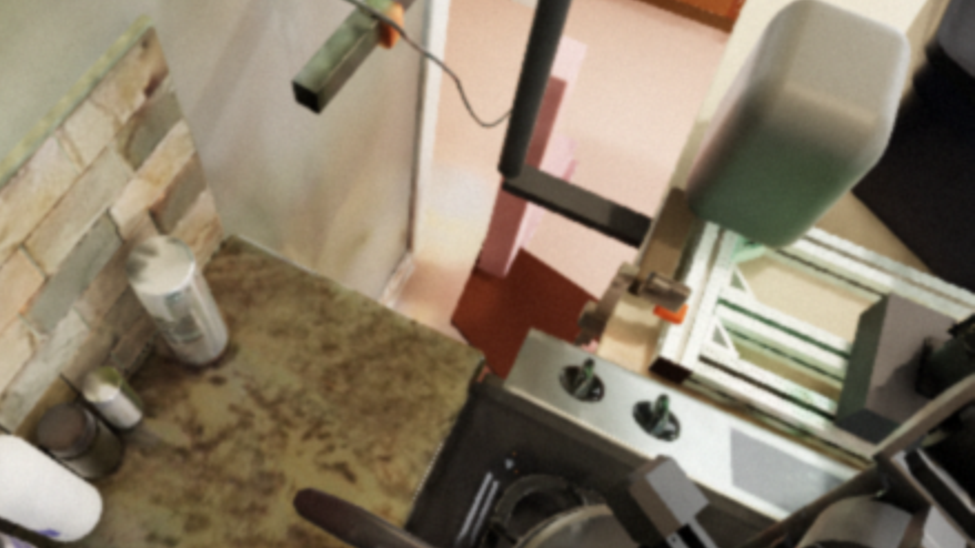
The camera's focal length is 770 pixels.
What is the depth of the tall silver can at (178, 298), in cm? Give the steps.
True span ~ 5.1 cm
Edges: (148, 314), (206, 285)
Span in the image = sqrt((206 - 148)**2 + (314 - 285)**2) = 65 px
Distance = focal length * true span / span in the image = 770 * 5.1 / 65 = 60.4 cm
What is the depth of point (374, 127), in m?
1.146
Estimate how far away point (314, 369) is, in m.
0.723
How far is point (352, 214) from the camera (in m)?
1.232
